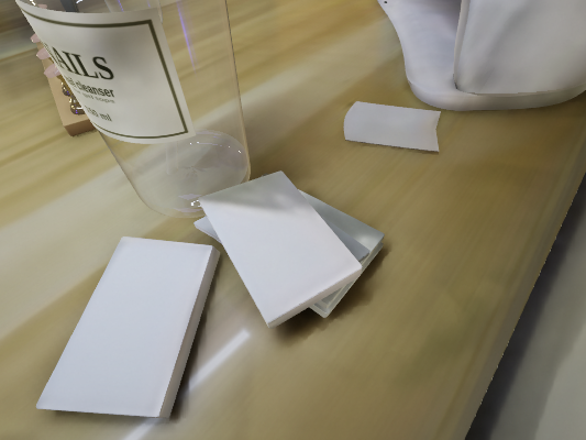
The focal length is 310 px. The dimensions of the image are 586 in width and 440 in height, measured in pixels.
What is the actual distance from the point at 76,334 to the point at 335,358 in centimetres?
9.1

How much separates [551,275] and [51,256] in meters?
0.257

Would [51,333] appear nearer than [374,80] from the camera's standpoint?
Yes

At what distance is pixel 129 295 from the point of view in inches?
4.56

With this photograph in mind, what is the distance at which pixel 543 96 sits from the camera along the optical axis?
7.68 inches

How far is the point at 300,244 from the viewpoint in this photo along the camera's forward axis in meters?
0.114

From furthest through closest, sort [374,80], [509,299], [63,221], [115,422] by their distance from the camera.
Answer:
[374,80]
[63,221]
[509,299]
[115,422]

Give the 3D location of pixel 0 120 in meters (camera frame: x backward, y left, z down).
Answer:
(-0.189, 0.174, -0.059)

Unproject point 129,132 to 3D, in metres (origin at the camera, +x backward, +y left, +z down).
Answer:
(-0.104, 0.054, -0.029)

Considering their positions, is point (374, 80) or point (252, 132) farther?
point (374, 80)

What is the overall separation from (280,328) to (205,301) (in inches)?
1.24

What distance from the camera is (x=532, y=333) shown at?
148mm

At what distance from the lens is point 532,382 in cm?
12.1

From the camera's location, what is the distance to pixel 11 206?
151 millimetres

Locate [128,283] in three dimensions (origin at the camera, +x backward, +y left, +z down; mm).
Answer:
(-119, 63, 24)

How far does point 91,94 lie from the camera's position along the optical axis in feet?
0.310

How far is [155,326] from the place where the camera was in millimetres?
109

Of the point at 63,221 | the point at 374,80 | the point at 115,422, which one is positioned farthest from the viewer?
the point at 374,80

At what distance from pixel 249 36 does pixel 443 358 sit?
0.876ft

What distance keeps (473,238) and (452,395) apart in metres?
0.071

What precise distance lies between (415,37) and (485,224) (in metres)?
0.181

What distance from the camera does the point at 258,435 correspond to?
0.098 metres
